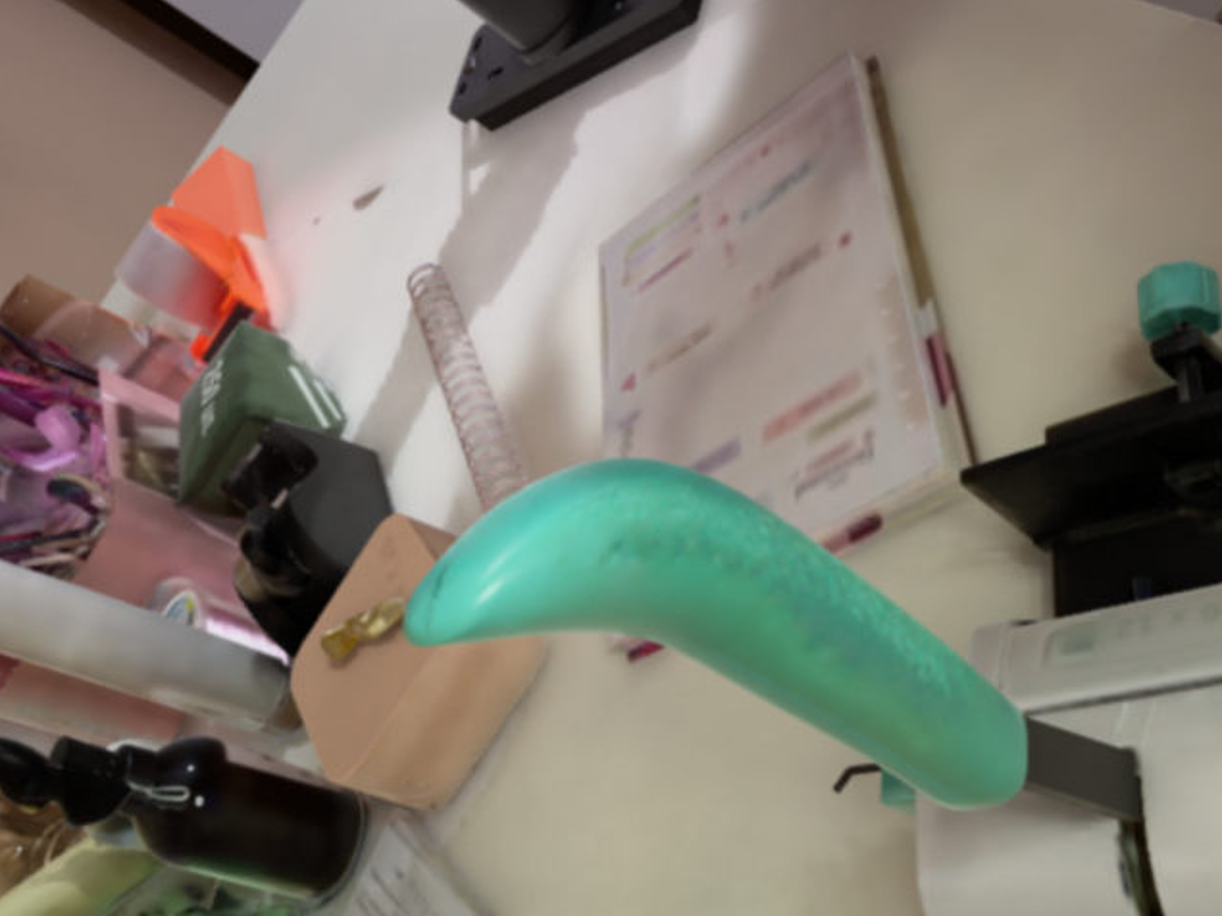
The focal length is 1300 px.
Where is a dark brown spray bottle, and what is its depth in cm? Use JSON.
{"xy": [235, 828], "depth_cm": 53.7}
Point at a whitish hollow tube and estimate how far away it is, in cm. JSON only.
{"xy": [8, 609], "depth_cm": 56.9}
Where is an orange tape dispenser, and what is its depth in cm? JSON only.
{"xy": [224, 285], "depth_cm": 94.9}
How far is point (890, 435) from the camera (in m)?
0.429
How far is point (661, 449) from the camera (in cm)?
51.5
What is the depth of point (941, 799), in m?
0.219
